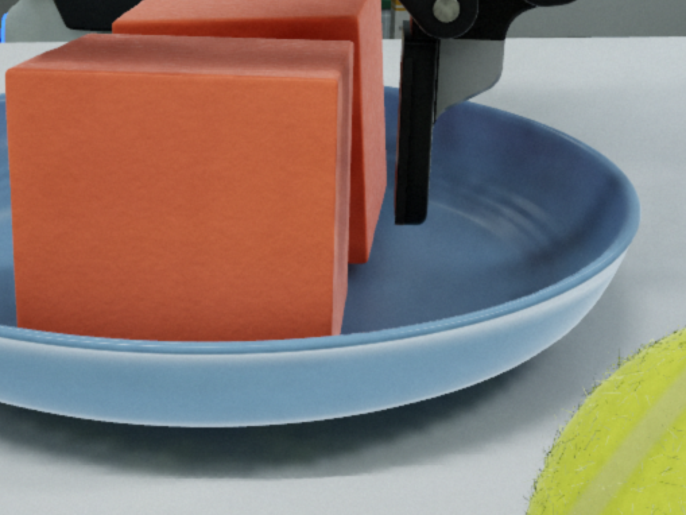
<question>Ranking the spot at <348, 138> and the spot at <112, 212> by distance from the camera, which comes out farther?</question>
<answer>spot at <348, 138></answer>
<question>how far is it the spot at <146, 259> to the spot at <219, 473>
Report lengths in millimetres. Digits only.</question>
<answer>43</answer>
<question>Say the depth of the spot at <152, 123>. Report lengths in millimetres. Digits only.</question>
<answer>230</answer>
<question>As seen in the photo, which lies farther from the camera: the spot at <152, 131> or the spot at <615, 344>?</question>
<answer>spot at <615, 344></answer>
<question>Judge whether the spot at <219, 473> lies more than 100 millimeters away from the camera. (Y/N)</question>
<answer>Y.</answer>
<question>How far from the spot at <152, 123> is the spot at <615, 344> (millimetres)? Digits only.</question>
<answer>123</answer>
